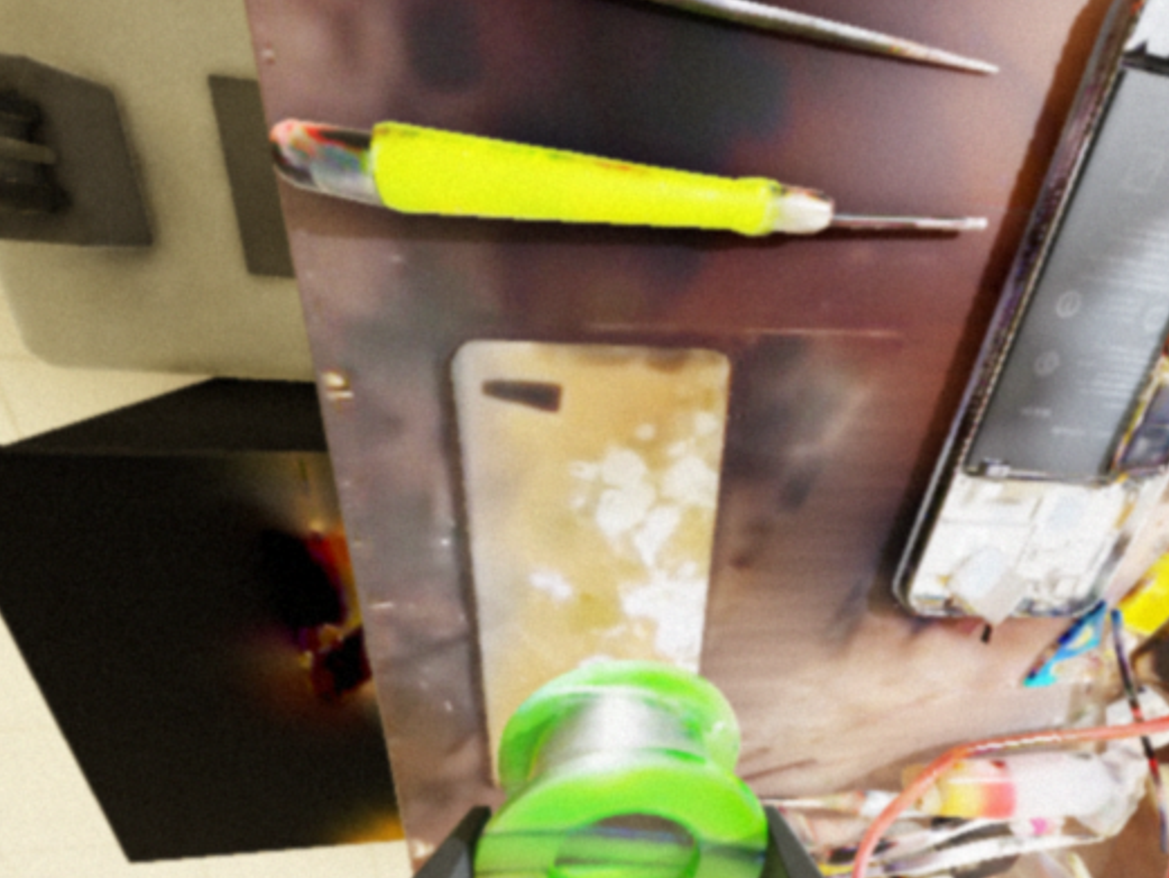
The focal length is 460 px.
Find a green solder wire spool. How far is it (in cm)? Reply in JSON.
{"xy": [640, 802], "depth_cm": 7.5}
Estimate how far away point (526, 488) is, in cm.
13.0
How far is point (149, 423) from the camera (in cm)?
53.6
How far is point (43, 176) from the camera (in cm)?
43.5
